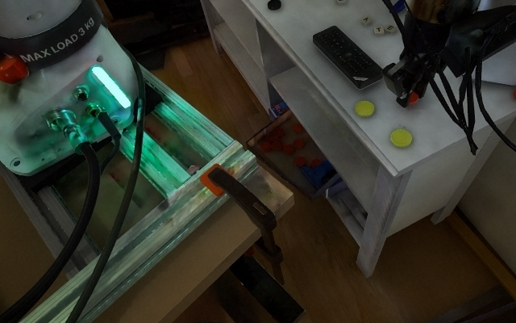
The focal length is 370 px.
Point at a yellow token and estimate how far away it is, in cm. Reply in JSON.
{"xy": [402, 136], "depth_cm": 60.6}
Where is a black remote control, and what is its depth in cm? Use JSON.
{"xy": [358, 67], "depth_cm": 67.5}
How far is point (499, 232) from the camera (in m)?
1.04
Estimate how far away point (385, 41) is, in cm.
74.0
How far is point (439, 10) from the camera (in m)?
0.45
